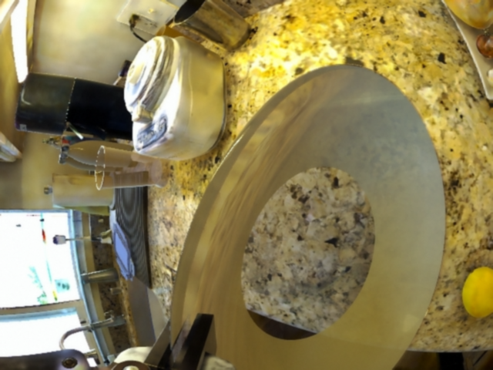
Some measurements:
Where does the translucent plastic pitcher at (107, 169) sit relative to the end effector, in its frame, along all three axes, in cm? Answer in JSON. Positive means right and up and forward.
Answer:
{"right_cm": -28.0, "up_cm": 11.7, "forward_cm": 30.8}
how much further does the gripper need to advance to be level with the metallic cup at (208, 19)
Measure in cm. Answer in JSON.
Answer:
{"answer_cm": 20.4}
